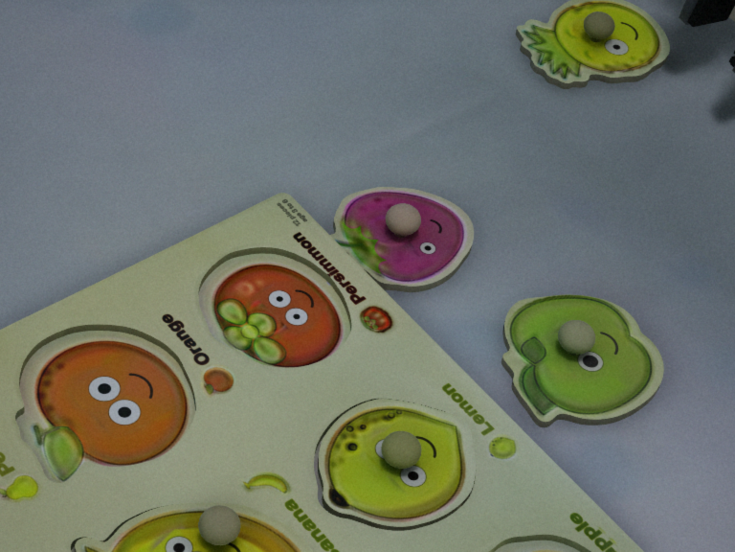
Give me the range from the camera to the point at (x=512, y=106).
A) 0.68 m
B) 3.06 m
C) 1.44 m
A) 0.68 m

What's farther from the viewpoint: the point at (x=487, y=125) or the point at (x=416, y=475)?
A) the point at (x=416, y=475)
B) the point at (x=487, y=125)
B) the point at (x=487, y=125)

From the point at (x=487, y=125), how far is the point at (x=115, y=175)?
A) 0.15 m
B) 0.31 m
C) 1.34 m
D) 0.64 m
A) 0.15 m

Guess how far the point at (x=283, y=243) is from the lens.
A) 0.06 m
B) 0.61 m
C) 0.14 m
D) 0.29 m
B) 0.61 m

Depth of the point at (x=29, y=287) from the viewer?
A) 0.59 m
B) 0.31 m
A) 0.59 m

